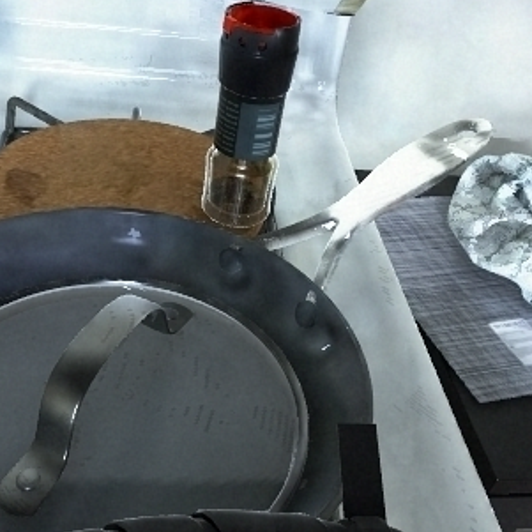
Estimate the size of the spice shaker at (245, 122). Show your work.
Actual span ≈ 12.1 cm
Edge pixels: (227, 226), (266, 5)
Span in the image = √((266 - 227)² + (226 - 5)²) = 224 px
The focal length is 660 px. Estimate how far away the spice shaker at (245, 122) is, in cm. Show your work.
Depth = focal length · actual span / span in the image = 660 · 12.1 / 224 = 35.7 cm
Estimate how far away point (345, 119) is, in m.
0.88
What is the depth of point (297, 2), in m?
0.56
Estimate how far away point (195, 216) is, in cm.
40.3
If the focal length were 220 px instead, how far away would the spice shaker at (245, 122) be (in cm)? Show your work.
Depth = focal length · actual span / span in the image = 220 · 12.1 / 224 = 11.9 cm
